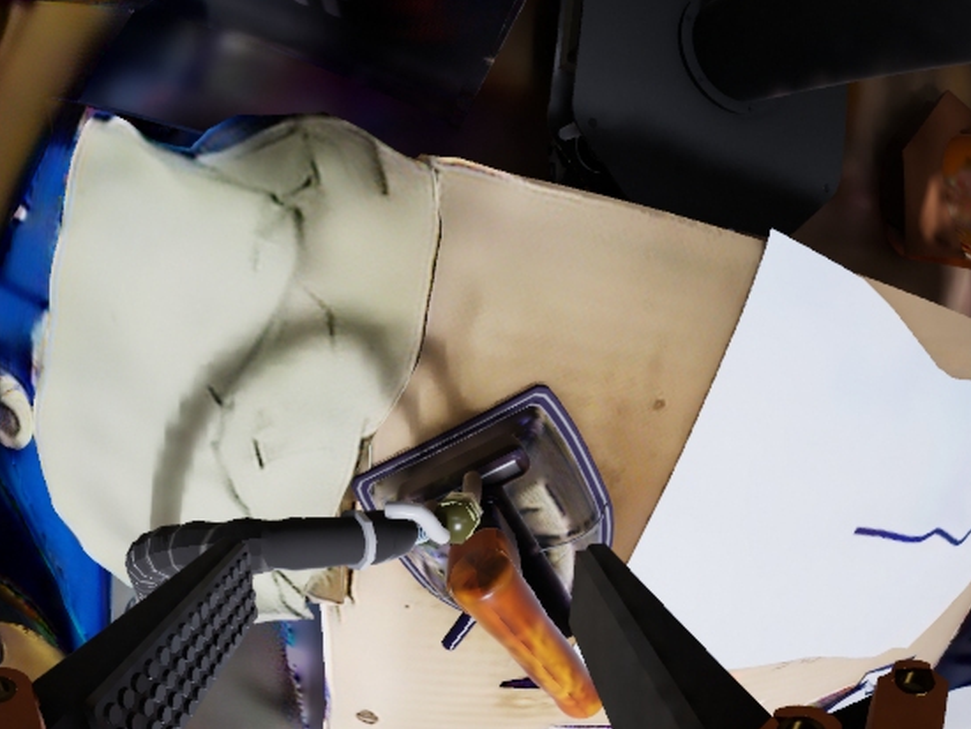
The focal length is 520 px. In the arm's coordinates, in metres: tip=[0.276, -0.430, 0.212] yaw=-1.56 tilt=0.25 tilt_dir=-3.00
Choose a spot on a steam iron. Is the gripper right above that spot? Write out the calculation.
Steam iron: at (511, 567)
Where the gripper would land: (421, 343)
Gap right in the image: about 0.039 m
Gap up in the image: about -0.071 m
Image right, in the arm's axes = (cos(yaw), sin(yaw)) = (cos(-1.56), sin(-1.56)) = (0.011, -1.000)
Image up, in the arm's axes = (-sin(yaw), cos(yaw)) = (1.000, 0.011)
Move = gap right * image right + gap up * image up = 0.039 * (0.011, -1.000) + (-0.071) * (1.000, 0.011) = (-0.071, -0.040) m
Goal = tip + move = (0.276, -0.430) + (-0.071, -0.040) = (0.205, -0.470) m
Distance to move = sqrt((-0.071)^2 + (-0.040)^2) = 0.081 m
Lined up (within 0.02 m)? 0.081 >= 0.02, so no
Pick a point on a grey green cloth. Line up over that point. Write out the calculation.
Grey green cloth: at (195, 359)
Where the gripper would land: (421, 343)
Gap right in the image: about -0.130 m
Gap up in the image: about 0.000 m
Image right, in the arm's axes = (cos(yaw), sin(yaw)) = (cos(-1.56), sin(-1.56)) = (0.011, -1.000)
Image up, in the arm's axes = (-sin(yaw), cos(yaw)) = (1.000, 0.011)
Move = gap right * image right + gap up * image up = -0.130 * (0.011, -1.000) + 0.000 * (1.000, 0.011) = (-0.001, 0.130) m
Goal = tip + move = (0.276, -0.430) + (-0.001, 0.130) = (0.275, -0.300) m
Distance to move = sqrt((-0.001)^2 + 0.130^2) = 0.130 m
Lined up already (within 0.02 m)? 0.130 >= 0.02, so no
